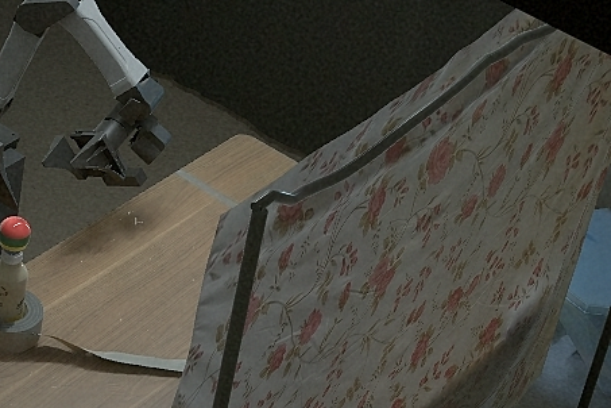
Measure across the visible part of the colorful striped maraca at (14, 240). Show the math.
Actual size ≈ 6.8 cm
Edge pixels: (14, 216), (14, 255)
Size in the image = 255 − 216 = 39 px
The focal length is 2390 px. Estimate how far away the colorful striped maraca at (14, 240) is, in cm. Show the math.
Distance from the camera = focal length × actual size / size in the image = 2390 × 6.8 / 39 = 416.7 cm
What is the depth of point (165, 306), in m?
4.382
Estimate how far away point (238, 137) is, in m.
4.845
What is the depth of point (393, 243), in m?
3.749
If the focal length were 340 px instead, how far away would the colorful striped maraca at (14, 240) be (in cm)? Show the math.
Distance from the camera = focal length × actual size / size in the image = 340 × 6.8 / 39 = 59.3 cm
